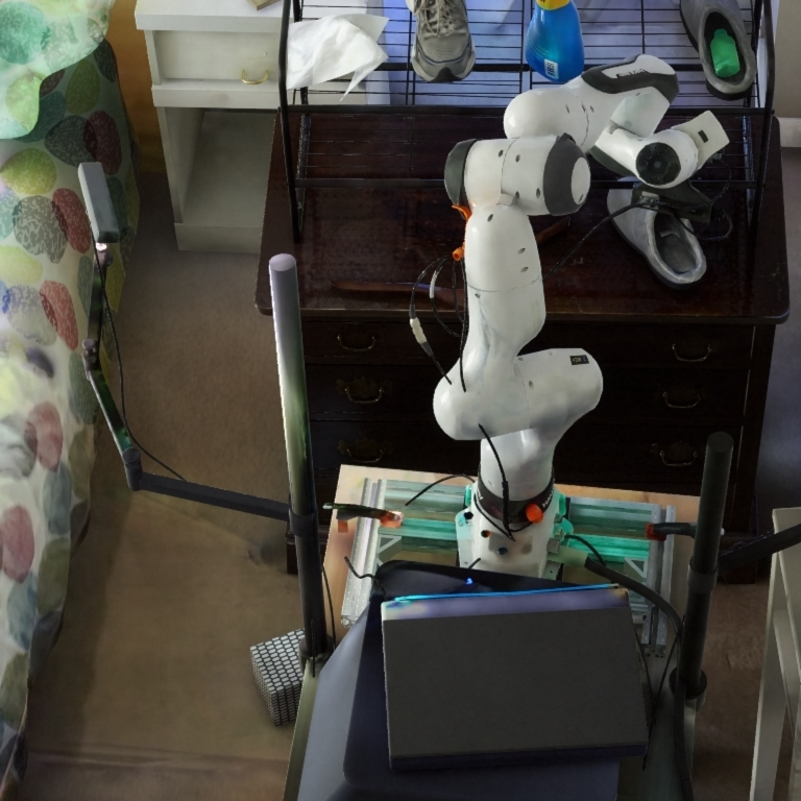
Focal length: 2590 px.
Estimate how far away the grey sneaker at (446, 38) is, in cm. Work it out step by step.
Real span ≈ 9.6 cm
Opposite edges: (414, 42), (471, 36)
Span in pixels = sqrt((471 - 414)^2 + (42 - 36)^2) = 57 px
Depth = focal length * real span / span in pixels = 2590 * 9.6 / 57 = 436.2 cm
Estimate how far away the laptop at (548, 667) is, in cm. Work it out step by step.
Real span ≈ 36.4 cm
Opposite edges: (384, 677), (638, 663)
Span in pixels = sqrt((638 - 384)^2 + (677 - 663)^2) = 254 px
Depth = focal length * real span / span in pixels = 2590 * 36.4 / 254 = 371.2 cm
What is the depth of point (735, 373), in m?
4.534
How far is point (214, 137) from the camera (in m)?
5.687
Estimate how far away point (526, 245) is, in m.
3.731
